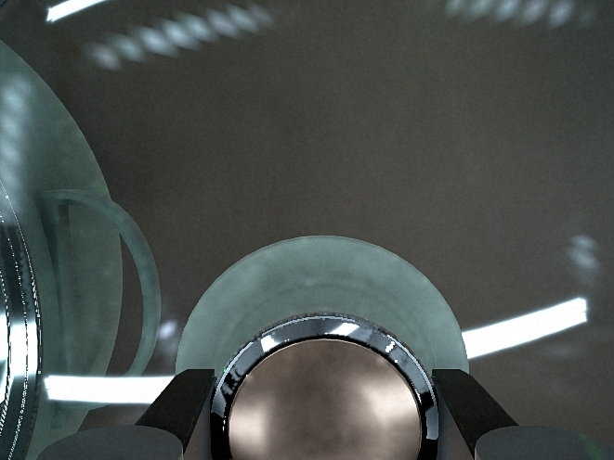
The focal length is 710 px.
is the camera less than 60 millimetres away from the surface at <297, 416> no
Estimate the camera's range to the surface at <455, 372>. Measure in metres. Looking through the camera, the surface at <455, 372> is about 0.130 metres away.
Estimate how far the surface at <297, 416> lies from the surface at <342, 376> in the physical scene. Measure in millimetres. Taking depth into account, the surface at <342, 376> and the surface at <297, 416> are 10 millimetres apart.
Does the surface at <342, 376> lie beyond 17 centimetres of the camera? no
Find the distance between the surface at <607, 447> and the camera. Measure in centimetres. Looking through the camera, the surface at <607, 447> is about 8.9 centimetres away.
